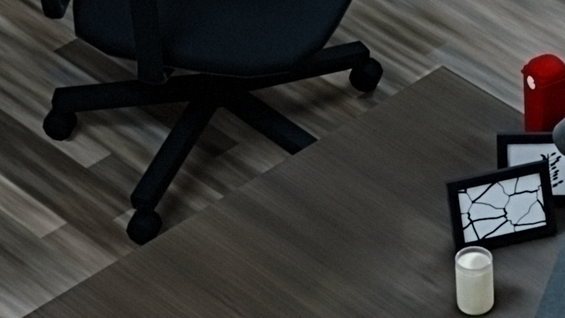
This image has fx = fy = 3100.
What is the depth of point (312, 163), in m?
4.61
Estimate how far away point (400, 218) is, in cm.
449.5
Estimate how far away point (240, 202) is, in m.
4.54
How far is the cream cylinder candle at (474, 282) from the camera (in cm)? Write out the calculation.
True size ~ 9.5 cm
Edge pixels: (473, 246), (476, 314)
Size in the image = sqrt((476 - 473)**2 + (314 - 246)**2) = 68 px
Depth = focal length * true size / size in the image = 3100 * 9.5 / 68 = 433.1 cm
